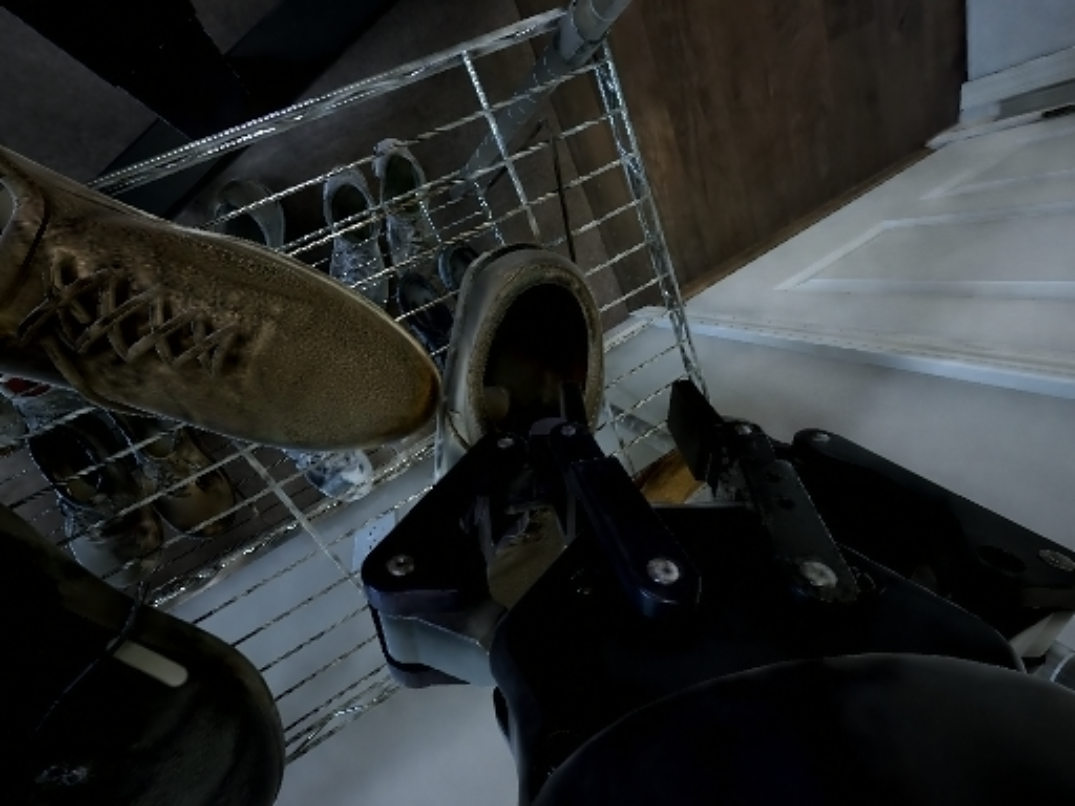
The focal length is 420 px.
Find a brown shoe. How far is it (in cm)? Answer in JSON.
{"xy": [154, 320], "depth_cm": 16.3}
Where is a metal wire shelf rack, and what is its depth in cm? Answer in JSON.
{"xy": [588, 19], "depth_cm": 25.5}
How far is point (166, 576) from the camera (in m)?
0.811
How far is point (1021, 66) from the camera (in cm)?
103.6
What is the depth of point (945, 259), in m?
0.646
